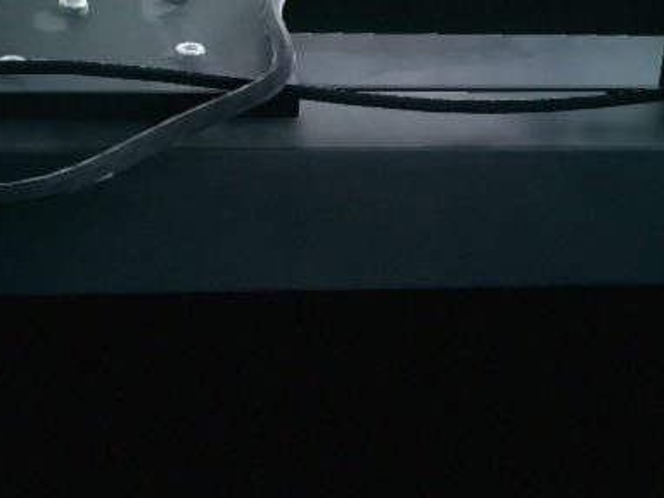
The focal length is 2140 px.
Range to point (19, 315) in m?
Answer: Approximately 0.582m.
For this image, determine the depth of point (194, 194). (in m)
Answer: Approximately 0.573m.
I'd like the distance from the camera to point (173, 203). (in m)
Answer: Approximately 0.573m.
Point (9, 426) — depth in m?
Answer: Approximately 0.598m.
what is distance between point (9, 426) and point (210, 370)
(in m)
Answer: Approximately 0.058m.
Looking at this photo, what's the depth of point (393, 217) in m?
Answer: Approximately 0.588m.
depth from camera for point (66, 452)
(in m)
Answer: Approximately 0.605m.
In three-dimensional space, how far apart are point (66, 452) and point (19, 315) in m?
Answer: Approximately 0.047m.
